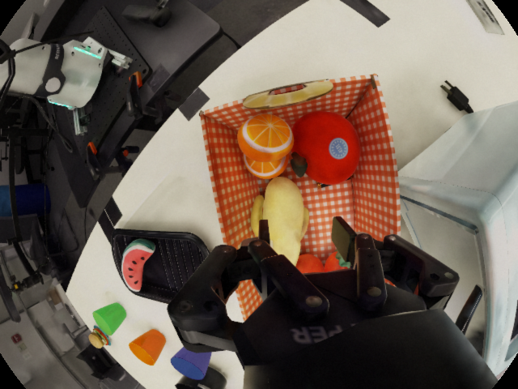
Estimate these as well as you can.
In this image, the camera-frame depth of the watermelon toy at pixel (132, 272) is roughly 0.32 metres.
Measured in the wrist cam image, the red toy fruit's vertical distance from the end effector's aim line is 0.06 metres up.
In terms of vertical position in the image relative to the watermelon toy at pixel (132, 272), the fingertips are further up.
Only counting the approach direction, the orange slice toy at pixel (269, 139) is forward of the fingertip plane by 0.05 metres.
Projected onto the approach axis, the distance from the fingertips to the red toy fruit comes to 0.04 metres.
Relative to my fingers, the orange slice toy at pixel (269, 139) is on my left.
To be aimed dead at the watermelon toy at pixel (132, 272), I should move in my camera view down.
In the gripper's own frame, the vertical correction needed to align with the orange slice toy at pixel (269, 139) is 0.07 metres up.
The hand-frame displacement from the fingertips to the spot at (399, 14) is 0.20 metres to the right, 0.30 metres up and 0.12 metres forward.
